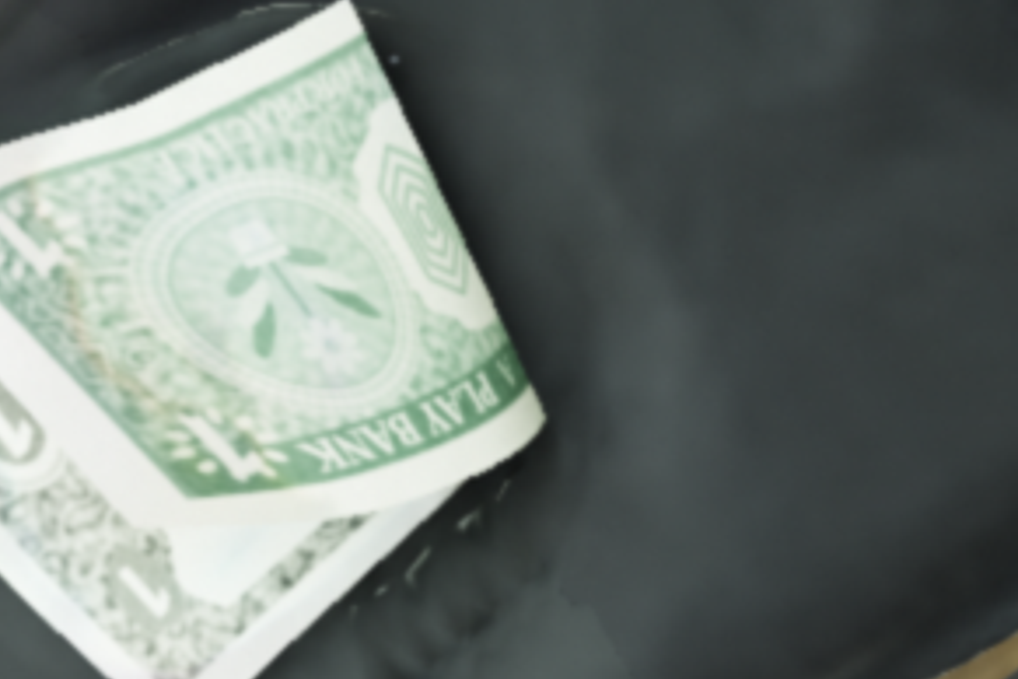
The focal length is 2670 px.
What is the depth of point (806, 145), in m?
0.36
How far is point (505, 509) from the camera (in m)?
0.38
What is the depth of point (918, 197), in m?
0.36
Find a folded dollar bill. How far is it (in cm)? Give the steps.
Position in the image: (85, 390)
Edge pixels: (37, 133), (396, 541)
Size in pixels = sqrt((396 - 37)^2 + (541 - 133)^2) = 543 px
Physical size: about 7.6 cm
Distance from the camera = focal length * physical size / size in pixels = 2670 * 7.6 / 543 = 37.4 cm
